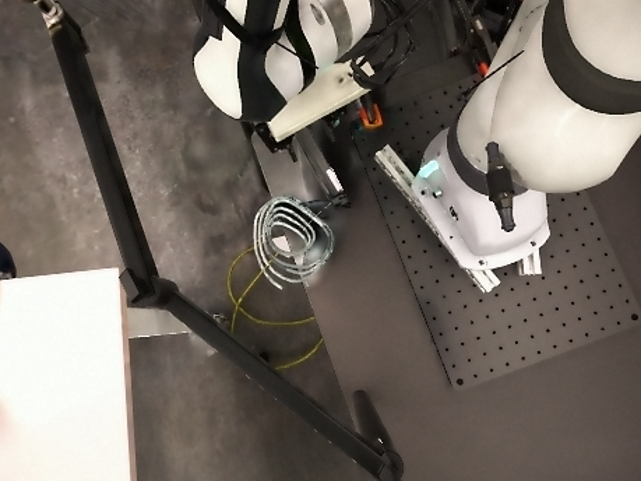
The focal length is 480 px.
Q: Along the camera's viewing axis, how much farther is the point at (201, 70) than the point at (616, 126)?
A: approximately 8.5 cm
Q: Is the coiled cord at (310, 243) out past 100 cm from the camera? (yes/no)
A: no
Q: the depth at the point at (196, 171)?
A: approximately 157.8 cm
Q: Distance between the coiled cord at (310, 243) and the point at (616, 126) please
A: approximately 47.9 cm
